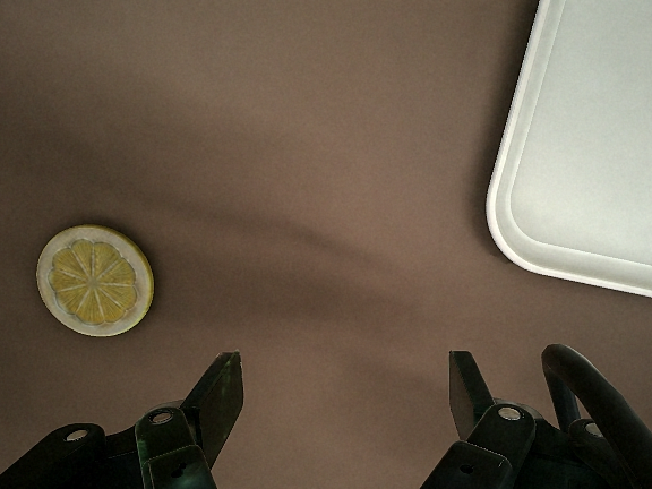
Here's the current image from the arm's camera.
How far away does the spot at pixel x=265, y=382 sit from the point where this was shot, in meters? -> 0.23 metres
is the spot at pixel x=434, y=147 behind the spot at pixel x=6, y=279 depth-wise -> nope
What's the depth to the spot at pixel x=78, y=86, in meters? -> 0.21 metres
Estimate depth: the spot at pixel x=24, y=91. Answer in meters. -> 0.21 metres
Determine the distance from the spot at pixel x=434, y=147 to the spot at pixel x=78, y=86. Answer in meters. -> 0.17 metres
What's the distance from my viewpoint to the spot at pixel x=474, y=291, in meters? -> 0.21 metres
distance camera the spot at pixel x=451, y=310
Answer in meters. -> 0.21 metres
